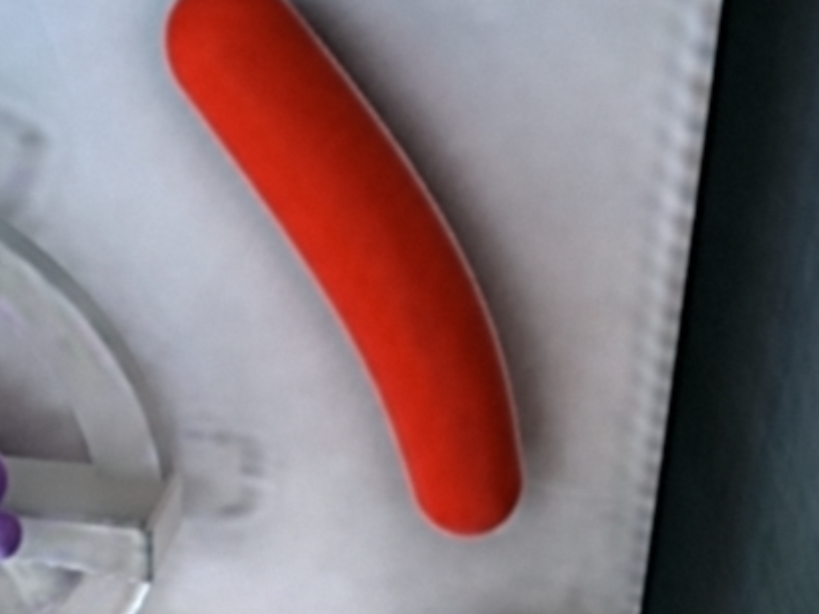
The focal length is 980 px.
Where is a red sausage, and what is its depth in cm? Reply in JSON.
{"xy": [461, 488], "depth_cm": 18.1}
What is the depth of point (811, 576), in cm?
19.7
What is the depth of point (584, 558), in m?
0.216
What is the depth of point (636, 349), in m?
0.194
